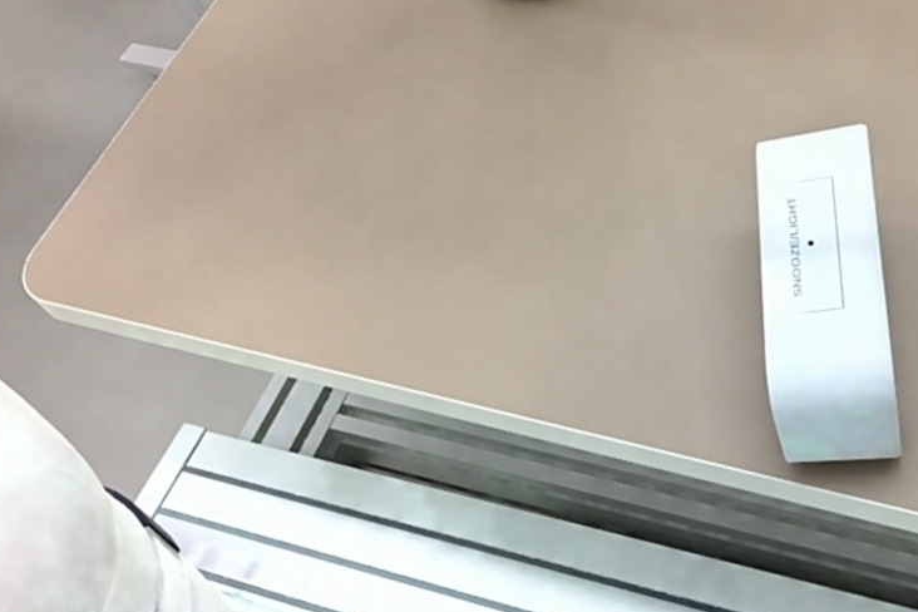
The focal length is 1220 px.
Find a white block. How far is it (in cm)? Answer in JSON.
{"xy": [858, 400], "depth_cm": 45.9}
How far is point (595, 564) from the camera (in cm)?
67.1
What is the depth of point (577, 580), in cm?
66.9
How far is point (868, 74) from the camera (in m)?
0.625
